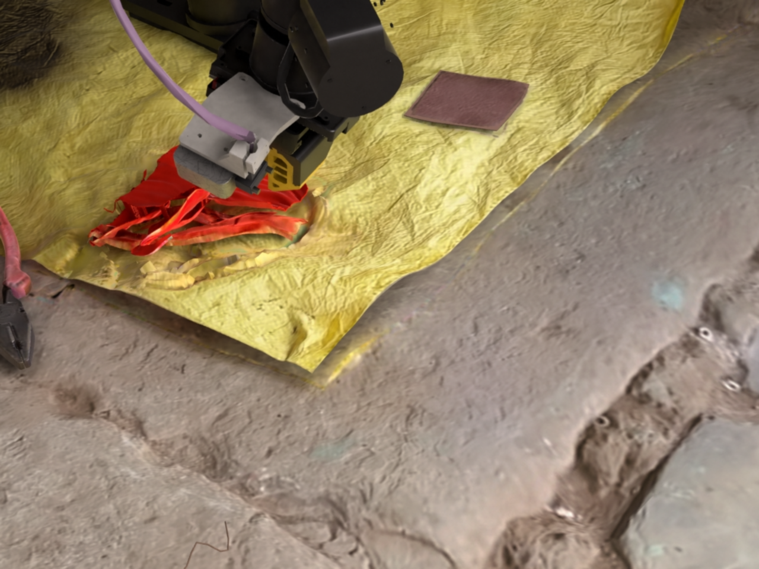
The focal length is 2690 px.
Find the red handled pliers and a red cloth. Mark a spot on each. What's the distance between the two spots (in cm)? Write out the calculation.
Red handled pliers: pixel (13, 316), depth ≈ 185.6 cm
Red cloth: pixel (121, 235), depth ≈ 189.0 cm
Offset in the image plane ≈ 9.0 cm
Depth offset = 189.0 − 185.6 = 3.4 cm
Distance = √(offset in the image plane² + depth offset²) = √(9.0² + 3.4²) = 9.6 cm
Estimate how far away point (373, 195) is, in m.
1.89
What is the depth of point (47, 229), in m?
1.94
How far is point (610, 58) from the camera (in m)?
1.98
